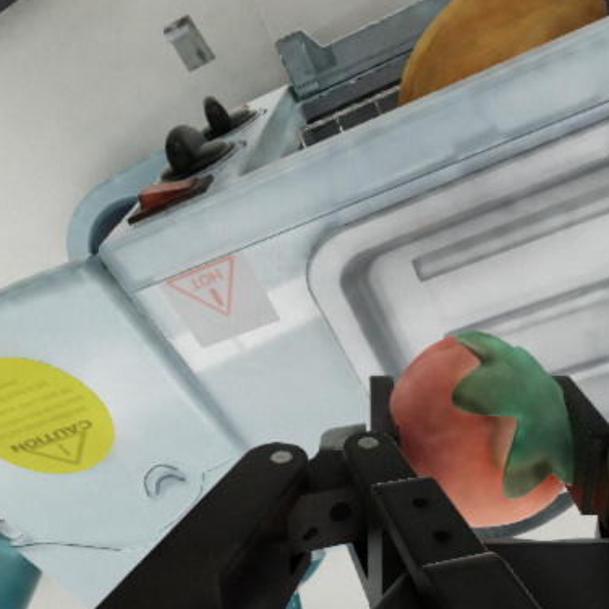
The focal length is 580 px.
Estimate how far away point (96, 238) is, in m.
0.367
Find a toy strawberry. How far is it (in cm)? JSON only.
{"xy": [506, 399], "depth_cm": 12.6}
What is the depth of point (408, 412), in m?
0.133
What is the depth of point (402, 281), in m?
0.210
